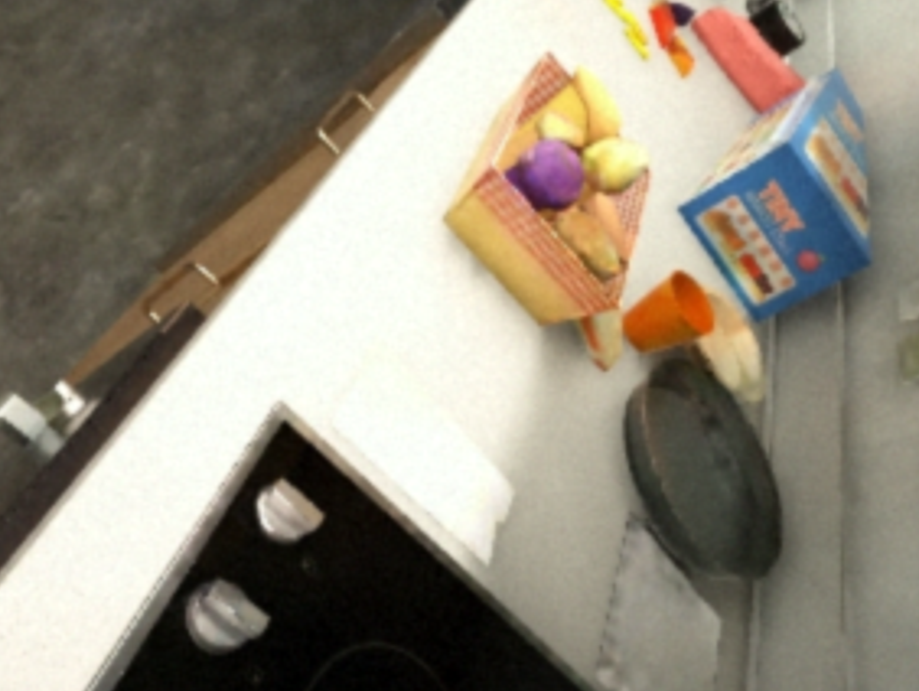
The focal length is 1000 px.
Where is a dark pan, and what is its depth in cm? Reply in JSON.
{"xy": [676, 461], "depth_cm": 104.4}
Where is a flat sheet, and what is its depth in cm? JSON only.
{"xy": [663, 650], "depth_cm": 88.2}
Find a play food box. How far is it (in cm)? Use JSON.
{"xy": [796, 180], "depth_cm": 128.5}
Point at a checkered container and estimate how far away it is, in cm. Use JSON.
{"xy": [506, 239], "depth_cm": 92.2}
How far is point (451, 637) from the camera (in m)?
0.704
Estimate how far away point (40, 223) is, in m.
1.638
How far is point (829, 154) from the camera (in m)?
1.390
